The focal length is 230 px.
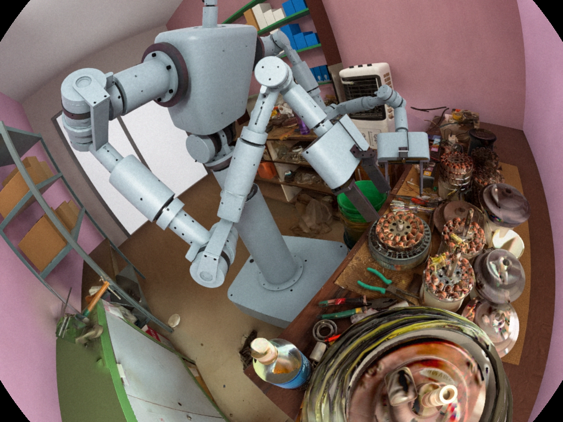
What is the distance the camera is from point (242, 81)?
0.579 meters

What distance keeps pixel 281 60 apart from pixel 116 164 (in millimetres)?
345

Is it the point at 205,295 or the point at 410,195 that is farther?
the point at 205,295

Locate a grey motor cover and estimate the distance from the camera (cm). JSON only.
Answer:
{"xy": [496, 272], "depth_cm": 29.9}

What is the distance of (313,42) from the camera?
1.299 metres

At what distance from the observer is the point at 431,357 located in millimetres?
196

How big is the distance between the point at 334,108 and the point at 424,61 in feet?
2.834

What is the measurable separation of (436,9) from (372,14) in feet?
1.444

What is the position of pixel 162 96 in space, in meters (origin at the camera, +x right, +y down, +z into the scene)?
(-0.282, -0.271, 0.437)

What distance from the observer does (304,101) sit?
0.367 meters

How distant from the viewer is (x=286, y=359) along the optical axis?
0.965ft

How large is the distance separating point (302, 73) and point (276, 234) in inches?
26.55

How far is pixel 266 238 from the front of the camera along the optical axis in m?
0.919

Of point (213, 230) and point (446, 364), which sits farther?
point (213, 230)

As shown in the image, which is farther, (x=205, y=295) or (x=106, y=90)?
(x=205, y=295)

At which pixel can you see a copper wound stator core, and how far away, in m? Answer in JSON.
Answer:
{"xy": [403, 227], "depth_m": 0.554}

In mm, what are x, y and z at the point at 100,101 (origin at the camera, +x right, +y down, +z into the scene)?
(-275, -166, 238)

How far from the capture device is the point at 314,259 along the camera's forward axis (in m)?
1.148

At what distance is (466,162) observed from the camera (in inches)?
21.09
